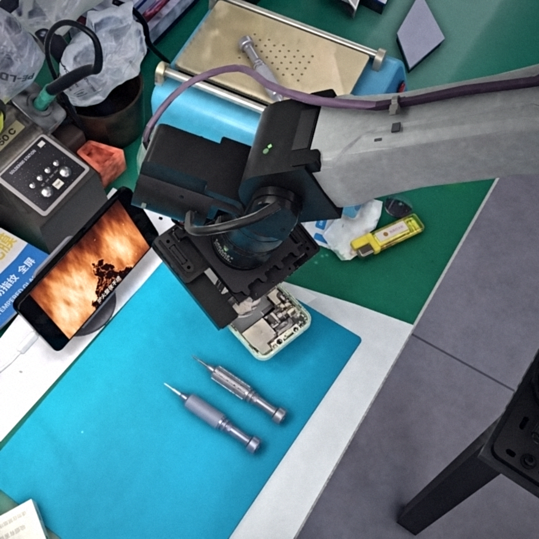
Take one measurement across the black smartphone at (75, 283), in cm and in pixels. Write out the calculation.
True size ~ 16.3 cm
Edges: (33, 329), (144, 211)
Size in the image = sqrt((144 - 33)**2 + (329 - 211)**2) = 162 px
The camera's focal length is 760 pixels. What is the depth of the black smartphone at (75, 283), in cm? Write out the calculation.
Depth = focal length * true size / size in the image = 760 * 16.3 / 162 = 76.5 cm
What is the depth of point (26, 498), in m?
0.706
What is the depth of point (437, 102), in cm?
45.8
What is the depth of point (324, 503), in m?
1.440
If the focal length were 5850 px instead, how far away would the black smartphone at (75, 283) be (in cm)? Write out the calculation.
Depth = focal length * true size / size in the image = 5850 * 16.3 / 162 = 588.6 cm
